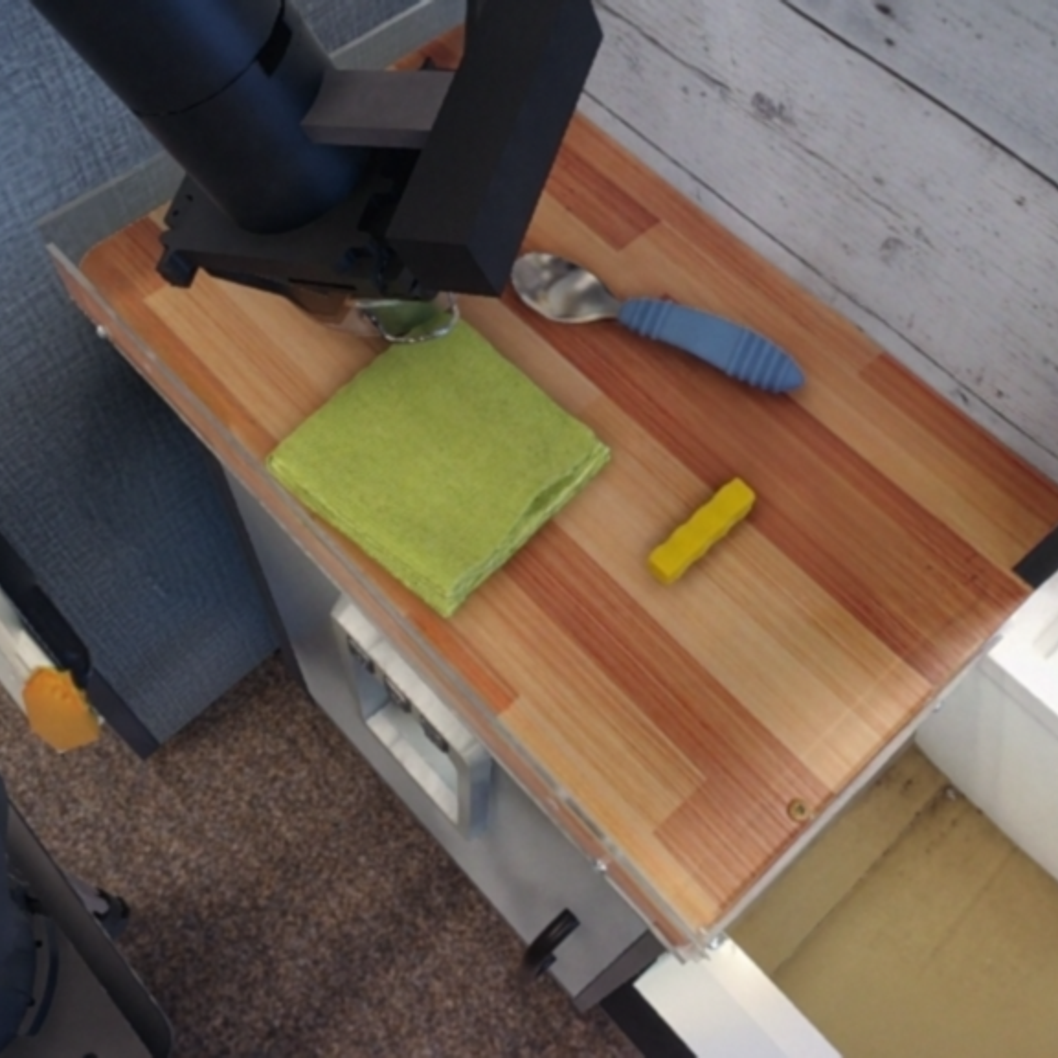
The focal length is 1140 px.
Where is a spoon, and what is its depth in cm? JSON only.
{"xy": [766, 370], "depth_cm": 47.6}
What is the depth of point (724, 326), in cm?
48.0
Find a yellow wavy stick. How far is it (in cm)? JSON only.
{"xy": [709, 520], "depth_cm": 44.5}
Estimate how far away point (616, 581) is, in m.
0.446
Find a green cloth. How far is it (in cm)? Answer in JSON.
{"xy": [480, 430], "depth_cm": 46.5}
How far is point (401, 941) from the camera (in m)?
0.880
